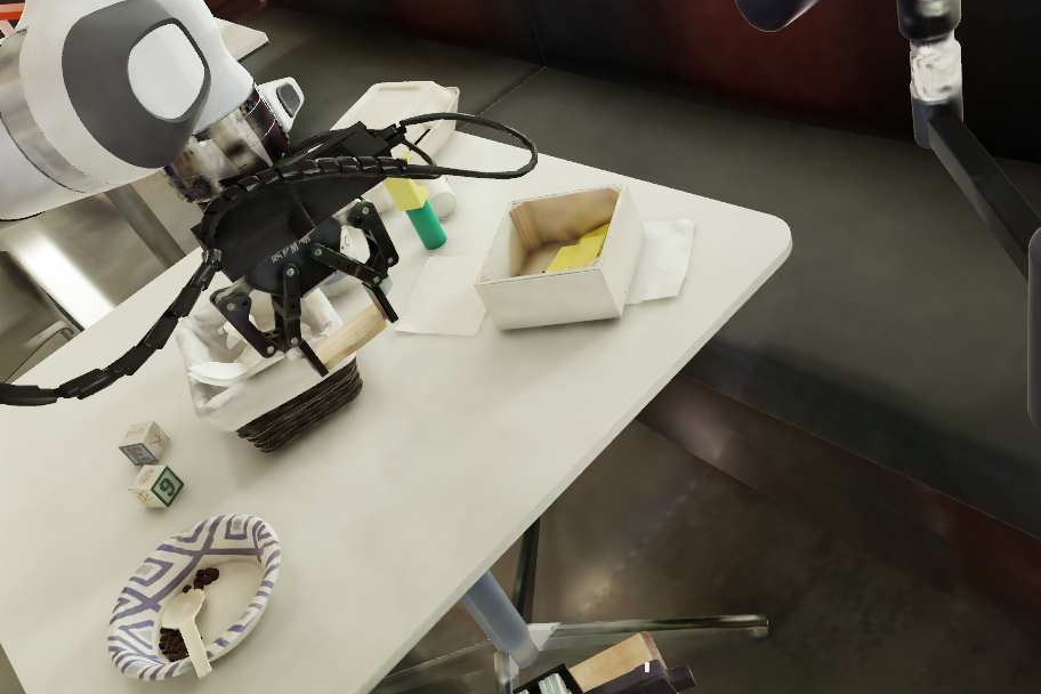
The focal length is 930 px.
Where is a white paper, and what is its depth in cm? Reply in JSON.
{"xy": [650, 273], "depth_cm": 91.7}
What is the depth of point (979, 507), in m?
1.016
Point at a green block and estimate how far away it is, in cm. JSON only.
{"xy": [422, 218], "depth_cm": 104.8}
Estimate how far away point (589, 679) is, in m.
0.649
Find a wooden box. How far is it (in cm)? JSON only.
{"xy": [574, 293], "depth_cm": 87.1}
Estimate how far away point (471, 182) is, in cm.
116.5
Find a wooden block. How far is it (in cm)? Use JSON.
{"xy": [339, 352], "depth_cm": 75.6}
